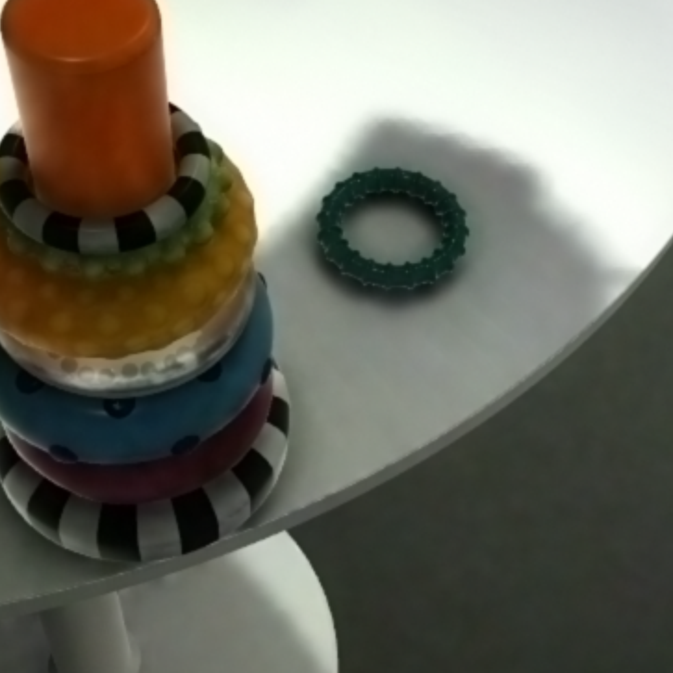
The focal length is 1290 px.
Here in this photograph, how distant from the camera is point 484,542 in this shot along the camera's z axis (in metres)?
1.581

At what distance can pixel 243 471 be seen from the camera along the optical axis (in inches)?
17.34

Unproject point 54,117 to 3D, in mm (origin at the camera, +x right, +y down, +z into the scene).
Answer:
(-70, -54, 328)

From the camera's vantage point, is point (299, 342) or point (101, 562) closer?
point (101, 562)

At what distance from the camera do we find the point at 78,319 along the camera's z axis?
1.170ft

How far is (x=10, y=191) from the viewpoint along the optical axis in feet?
1.159

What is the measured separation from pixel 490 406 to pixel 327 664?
1026mm

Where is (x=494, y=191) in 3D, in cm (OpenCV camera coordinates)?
(6.8, -6.2, 55.5)

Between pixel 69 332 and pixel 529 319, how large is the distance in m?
0.217

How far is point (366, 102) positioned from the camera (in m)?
0.584

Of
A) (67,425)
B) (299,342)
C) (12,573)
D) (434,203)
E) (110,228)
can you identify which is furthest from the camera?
(434,203)

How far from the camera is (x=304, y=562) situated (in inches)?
60.30

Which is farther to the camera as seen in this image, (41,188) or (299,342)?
(299,342)

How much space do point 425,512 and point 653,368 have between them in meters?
0.397

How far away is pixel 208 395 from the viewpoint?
0.396 metres

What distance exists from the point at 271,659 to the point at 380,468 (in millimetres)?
1038

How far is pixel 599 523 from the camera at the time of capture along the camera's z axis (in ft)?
5.257
